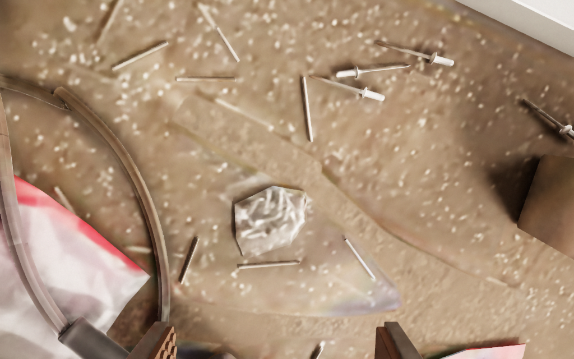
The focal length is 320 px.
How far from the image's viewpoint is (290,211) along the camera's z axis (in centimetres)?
17.7

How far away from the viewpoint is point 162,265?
183 mm

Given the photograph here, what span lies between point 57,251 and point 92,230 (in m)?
0.018

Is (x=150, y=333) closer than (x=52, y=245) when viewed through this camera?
Yes

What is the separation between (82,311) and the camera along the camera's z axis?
0.166 metres

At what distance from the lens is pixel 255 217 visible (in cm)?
17.9

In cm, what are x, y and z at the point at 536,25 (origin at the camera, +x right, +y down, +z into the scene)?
(12.1, -7.5, 15.3)

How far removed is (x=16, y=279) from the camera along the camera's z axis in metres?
0.154

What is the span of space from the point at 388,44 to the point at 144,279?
185 millimetres

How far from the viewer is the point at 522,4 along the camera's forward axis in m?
0.143

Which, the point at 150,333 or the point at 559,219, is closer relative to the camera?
the point at 150,333

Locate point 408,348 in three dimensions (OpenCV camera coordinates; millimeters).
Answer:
(36, 50, 93)

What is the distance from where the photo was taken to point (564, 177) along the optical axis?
16.0cm

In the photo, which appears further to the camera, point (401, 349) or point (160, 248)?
point (160, 248)

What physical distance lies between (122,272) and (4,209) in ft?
0.201

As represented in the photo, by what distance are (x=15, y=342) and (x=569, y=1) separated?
0.317 m

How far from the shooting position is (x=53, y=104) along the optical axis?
0.166 m
